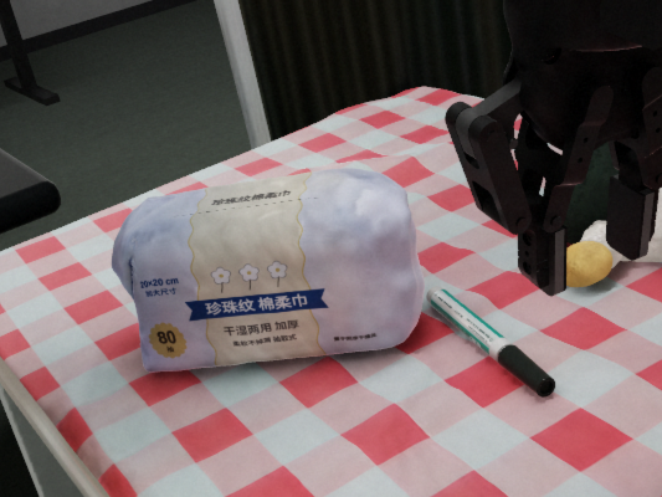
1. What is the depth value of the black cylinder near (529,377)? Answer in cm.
It's roughly 59.3 cm from the lens.
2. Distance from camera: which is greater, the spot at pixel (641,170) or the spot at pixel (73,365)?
The more distant is the spot at pixel (73,365).
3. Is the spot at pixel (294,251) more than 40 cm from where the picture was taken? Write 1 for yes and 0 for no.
1
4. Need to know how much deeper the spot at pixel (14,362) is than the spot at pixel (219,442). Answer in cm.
Around 14.5 cm deeper.
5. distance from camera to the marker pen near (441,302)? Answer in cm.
I'd say 69.1 cm.
